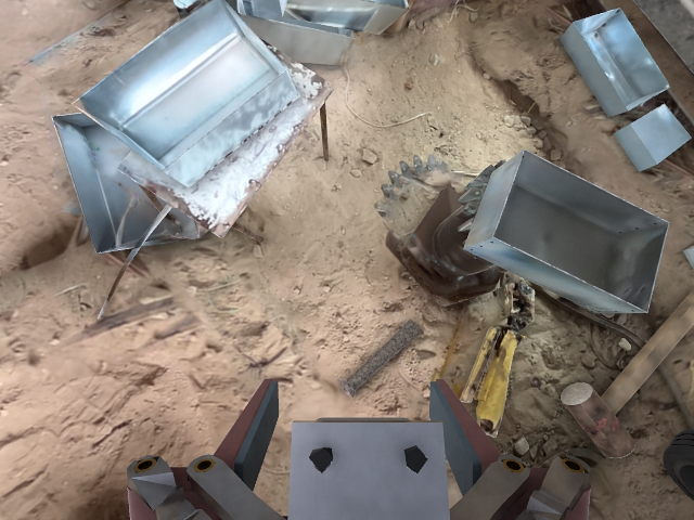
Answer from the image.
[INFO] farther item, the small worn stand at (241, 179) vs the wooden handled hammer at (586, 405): the wooden handled hammer
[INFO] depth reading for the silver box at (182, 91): 338 millimeters
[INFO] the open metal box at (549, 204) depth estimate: 346 millimeters
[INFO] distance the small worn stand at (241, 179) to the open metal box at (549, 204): 315 millimeters
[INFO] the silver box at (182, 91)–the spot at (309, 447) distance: 379 millimeters
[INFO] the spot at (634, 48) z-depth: 578 millimeters
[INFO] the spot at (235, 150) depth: 344 millimeters
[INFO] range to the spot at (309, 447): 59 millimeters
